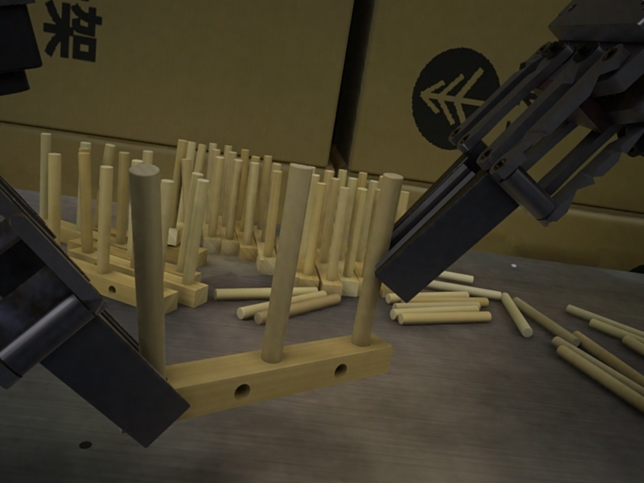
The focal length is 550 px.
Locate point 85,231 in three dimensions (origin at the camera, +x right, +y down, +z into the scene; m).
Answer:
(-0.204, -0.008, 0.479)

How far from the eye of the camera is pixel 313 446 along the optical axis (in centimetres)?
29.0

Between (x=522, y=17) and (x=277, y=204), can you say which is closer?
(x=277, y=204)

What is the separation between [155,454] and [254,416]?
0.196 feet

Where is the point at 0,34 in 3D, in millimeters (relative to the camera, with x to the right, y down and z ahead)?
(-83, -53, 143)

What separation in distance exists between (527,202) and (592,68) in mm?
54

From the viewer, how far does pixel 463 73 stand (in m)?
0.748

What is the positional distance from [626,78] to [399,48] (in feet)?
1.887

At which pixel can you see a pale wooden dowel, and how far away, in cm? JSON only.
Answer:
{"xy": [377, 249], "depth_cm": 25.7}

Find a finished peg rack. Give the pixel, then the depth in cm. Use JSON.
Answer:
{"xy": [193, 298], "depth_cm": 43.8}

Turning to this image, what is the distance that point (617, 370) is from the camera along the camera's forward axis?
1.433ft

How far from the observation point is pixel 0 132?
0.750 metres

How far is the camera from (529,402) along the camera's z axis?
37.1 cm

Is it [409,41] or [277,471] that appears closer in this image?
[277,471]

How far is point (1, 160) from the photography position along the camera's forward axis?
2.492 feet

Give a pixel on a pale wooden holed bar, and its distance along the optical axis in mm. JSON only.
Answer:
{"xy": [259, 384], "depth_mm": 235}

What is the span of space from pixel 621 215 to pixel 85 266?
2.368ft

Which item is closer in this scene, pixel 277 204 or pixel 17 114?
pixel 277 204

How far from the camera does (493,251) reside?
2.671 feet

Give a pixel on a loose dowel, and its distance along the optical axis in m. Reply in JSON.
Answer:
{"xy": [479, 315], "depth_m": 0.497}

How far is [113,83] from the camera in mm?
738
